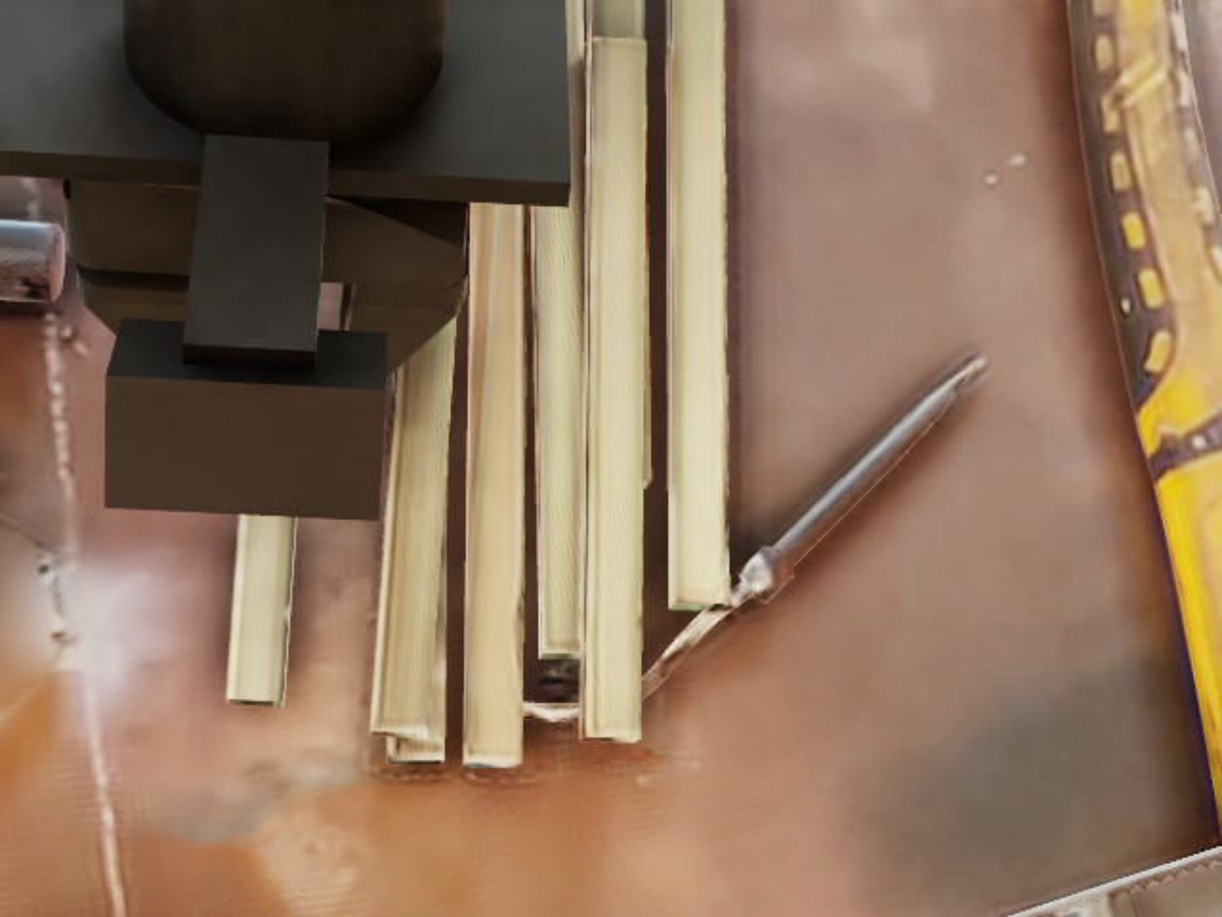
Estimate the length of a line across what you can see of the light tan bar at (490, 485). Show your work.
Actual size ≈ 1.2 cm
Edge pixels: (466, 485), (524, 485)
Size in the image = 524 - 466 = 58 px
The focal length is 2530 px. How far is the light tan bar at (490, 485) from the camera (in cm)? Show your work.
Depth = focal length · actual size / size in the image = 2530 · 1.2 / 58 = 52.3 cm
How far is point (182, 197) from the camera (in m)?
0.44
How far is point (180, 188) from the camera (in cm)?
43.8
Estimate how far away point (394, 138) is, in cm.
44.0
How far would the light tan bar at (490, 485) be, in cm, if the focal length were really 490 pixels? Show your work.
Depth = focal length · actual size / size in the image = 490 · 1.2 / 58 = 10.1 cm
